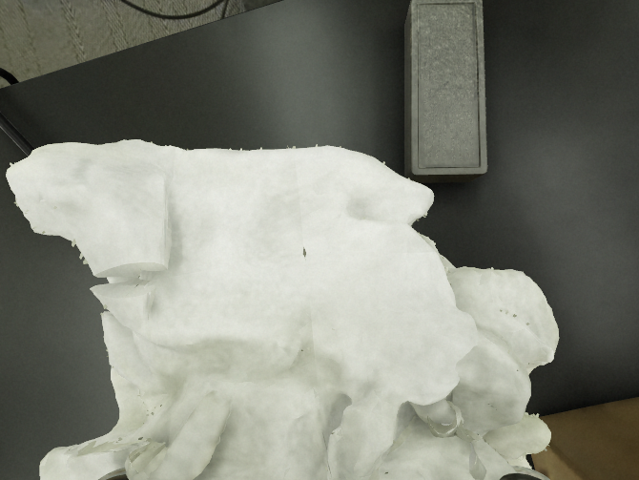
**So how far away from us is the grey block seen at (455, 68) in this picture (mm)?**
229 millimetres.

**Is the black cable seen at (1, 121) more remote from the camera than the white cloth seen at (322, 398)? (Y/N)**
Y

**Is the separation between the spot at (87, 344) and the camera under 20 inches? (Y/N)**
Y

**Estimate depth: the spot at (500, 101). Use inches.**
Somewhere near 10.1 inches.

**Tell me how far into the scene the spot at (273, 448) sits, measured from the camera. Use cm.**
That's 8.5 centimetres.

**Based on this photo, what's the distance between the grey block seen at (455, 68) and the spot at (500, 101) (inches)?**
Best guess: 2.1 inches.

